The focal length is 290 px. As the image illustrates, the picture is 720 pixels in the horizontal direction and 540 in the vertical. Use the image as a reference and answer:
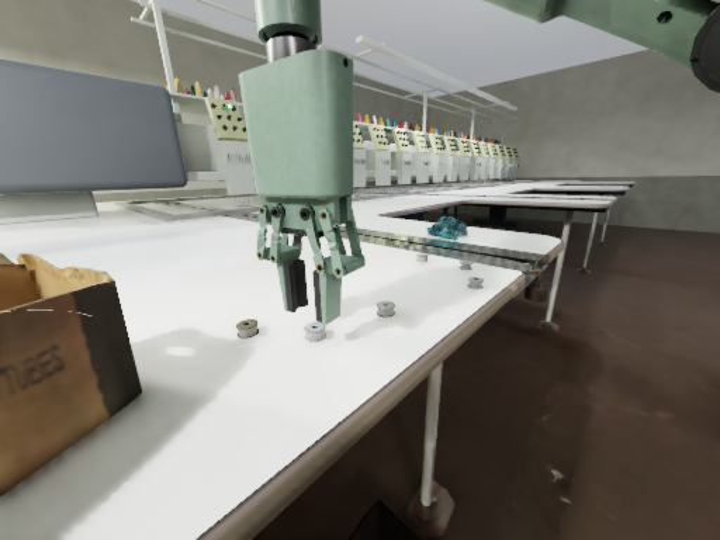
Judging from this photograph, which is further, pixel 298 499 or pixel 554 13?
pixel 298 499

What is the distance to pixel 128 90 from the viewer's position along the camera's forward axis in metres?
1.252

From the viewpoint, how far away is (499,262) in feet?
1.725

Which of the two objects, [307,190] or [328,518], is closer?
[307,190]

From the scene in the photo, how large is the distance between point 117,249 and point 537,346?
206.0 centimetres

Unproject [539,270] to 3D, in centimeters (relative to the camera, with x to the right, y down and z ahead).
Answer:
(35.6, 0.1, 56.8)

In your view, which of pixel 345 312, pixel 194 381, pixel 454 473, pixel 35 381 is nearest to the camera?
pixel 35 381

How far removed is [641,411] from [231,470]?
1804 millimetres

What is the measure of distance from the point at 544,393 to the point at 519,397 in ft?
0.452

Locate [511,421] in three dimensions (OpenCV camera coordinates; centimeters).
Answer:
(65.4, 65.4, 123.7)

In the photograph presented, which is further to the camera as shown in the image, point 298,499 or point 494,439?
point 494,439

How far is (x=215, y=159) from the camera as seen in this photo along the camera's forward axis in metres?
1.729

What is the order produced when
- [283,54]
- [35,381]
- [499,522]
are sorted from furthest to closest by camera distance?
[499,522] → [283,54] → [35,381]

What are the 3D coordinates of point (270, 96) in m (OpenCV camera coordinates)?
(-0.066, -0.128, 0.212)

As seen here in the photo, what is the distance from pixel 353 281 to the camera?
1.462ft

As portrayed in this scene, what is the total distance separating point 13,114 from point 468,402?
215.8 cm

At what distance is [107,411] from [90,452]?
1.07 inches

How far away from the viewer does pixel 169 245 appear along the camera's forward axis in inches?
28.66

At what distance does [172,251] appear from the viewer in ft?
2.195

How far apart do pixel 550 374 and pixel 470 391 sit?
47.8 cm

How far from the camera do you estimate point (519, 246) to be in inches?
24.91

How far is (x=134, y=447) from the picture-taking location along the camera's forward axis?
17.7 cm

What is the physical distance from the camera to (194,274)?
19.55 inches
